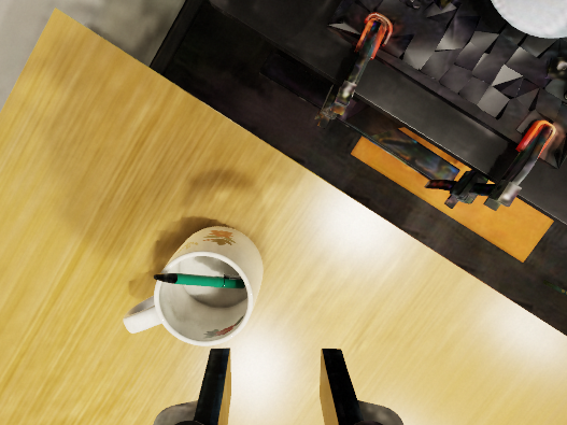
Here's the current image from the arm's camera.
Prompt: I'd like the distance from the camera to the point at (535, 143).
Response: roughly 0.450 m

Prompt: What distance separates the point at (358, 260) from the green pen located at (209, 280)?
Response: roughly 0.172 m

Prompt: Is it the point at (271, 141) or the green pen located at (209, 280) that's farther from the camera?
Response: the point at (271, 141)

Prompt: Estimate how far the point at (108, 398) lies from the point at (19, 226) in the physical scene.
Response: roughly 0.229 m

